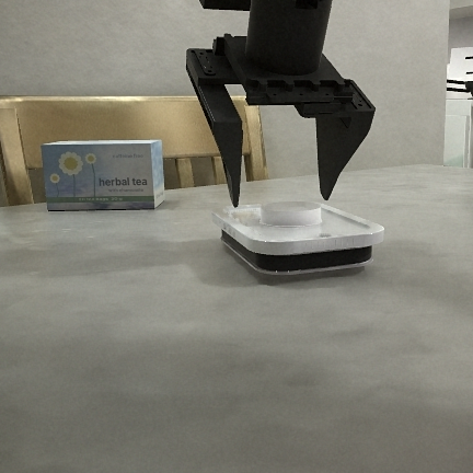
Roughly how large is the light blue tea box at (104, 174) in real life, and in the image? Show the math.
Real size ~ 13.8 cm
Edges: (44, 176), (163, 174)
Apparent size = sqrt((163 - 44)**2 + (176 - 174)**2) = 119 px
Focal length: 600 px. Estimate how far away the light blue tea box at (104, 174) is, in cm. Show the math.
Distance = focal length * real size / apparent size = 600 * 13.8 / 119 = 69.6 cm
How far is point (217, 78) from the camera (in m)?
0.451
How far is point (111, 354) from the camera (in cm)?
30.5
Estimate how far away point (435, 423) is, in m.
0.236
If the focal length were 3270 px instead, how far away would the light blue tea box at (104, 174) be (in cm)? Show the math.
Distance = focal length * real size / apparent size = 3270 * 13.8 / 119 = 379.2 cm
